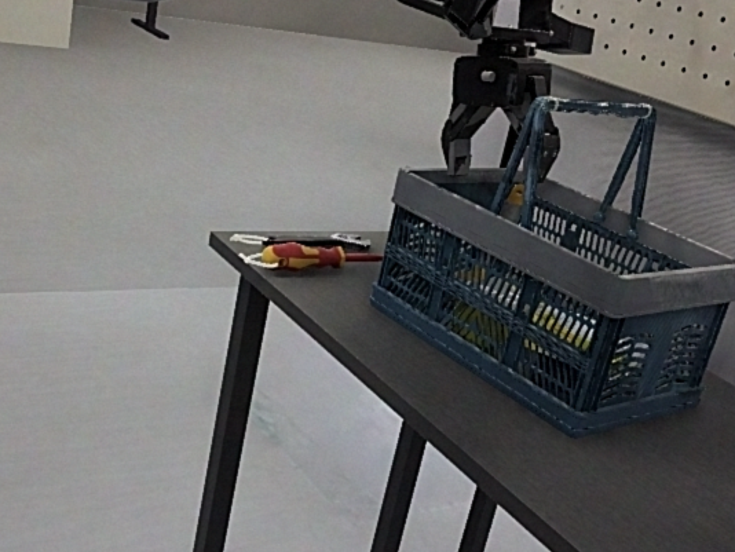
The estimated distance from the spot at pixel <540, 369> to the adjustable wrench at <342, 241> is 15in.
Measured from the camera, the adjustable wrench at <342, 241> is 48in away.
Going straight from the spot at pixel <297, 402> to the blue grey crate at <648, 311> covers 74in.
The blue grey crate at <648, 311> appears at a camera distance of 34in.
